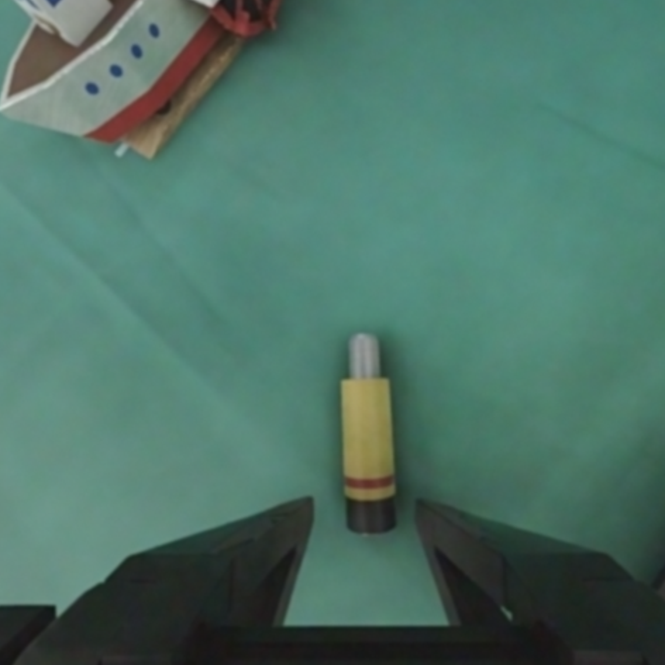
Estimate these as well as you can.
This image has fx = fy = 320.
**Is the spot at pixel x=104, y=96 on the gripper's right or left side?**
Left.

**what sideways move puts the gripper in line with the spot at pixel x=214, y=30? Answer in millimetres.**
Left by 91 mm.

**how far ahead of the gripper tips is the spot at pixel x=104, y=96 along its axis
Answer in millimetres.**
47 mm.

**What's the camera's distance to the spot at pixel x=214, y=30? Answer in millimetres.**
195 mm.

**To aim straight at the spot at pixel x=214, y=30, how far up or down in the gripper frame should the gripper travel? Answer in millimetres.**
Up by 256 mm.

